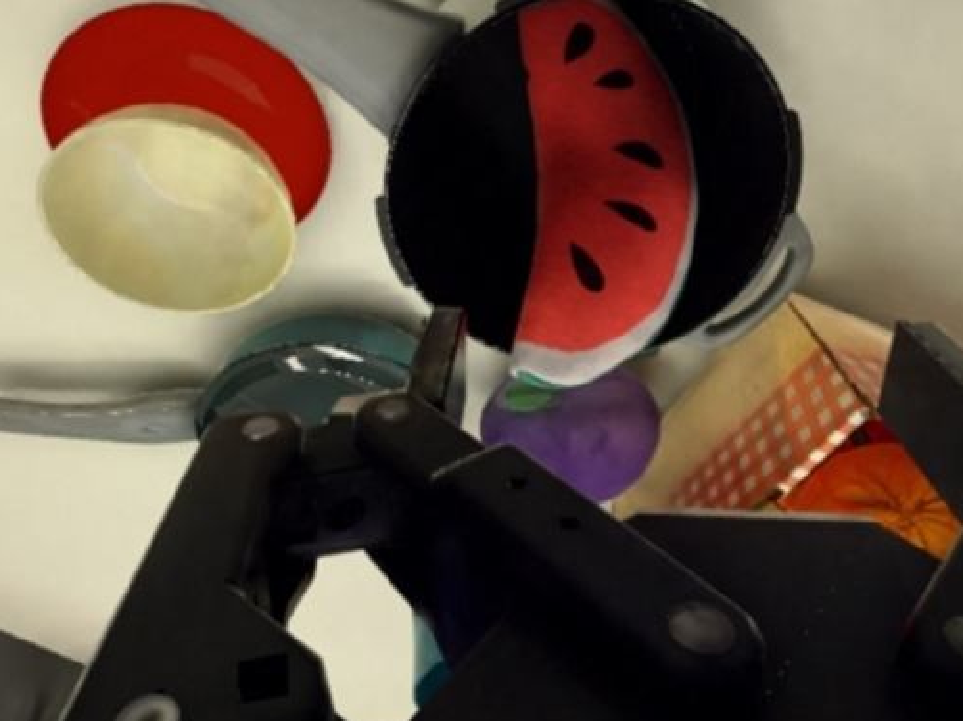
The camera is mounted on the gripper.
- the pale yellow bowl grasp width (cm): 8.2
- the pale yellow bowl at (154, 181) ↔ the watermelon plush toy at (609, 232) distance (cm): 17.5
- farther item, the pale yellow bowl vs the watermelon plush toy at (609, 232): pale yellow bowl
